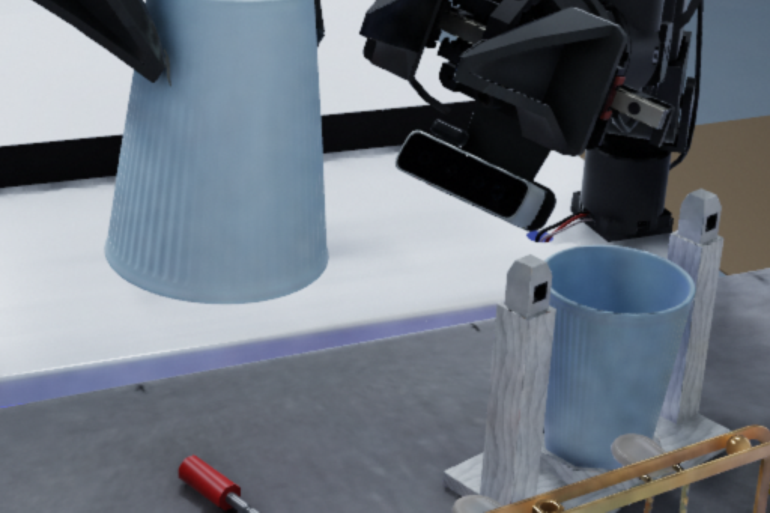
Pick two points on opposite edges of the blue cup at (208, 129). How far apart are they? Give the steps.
Actual span ≈ 6.9 cm
Opposite edges: (124, 129), (321, 129)
Apparent span = 321 - 124 = 197 px
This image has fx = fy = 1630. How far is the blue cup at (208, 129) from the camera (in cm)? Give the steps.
Depth = focal length * actual span / apparent span = 1630 * 6.9 / 197 = 57.1 cm
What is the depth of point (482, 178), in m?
0.771
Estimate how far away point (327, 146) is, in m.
1.270
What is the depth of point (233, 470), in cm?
87.2
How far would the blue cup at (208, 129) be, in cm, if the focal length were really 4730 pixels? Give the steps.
Depth = focal length * actual span / apparent span = 4730 * 6.9 / 197 = 165.7 cm
